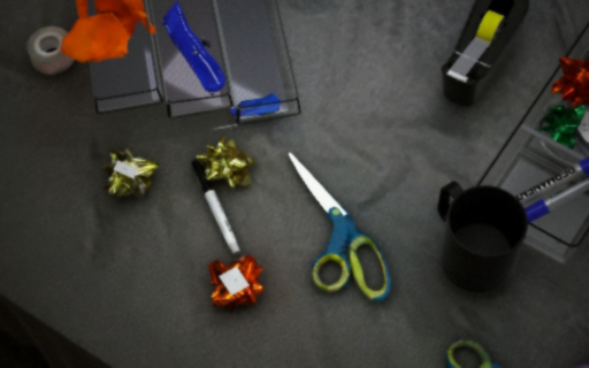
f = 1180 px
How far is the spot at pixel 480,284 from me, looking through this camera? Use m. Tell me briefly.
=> It's 1.25 metres away.
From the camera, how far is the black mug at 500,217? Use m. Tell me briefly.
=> It's about 1.27 metres away.
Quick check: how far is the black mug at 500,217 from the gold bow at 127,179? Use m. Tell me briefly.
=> Around 0.41 metres.
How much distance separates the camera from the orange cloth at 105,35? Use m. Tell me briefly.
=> Estimated at 1.34 metres.
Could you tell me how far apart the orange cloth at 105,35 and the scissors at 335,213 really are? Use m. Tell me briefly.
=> 0.33 metres
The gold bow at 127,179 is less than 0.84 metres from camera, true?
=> no
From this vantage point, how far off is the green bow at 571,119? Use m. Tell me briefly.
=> I'd estimate 1.32 metres.
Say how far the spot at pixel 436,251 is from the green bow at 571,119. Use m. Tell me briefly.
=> approx 0.21 metres
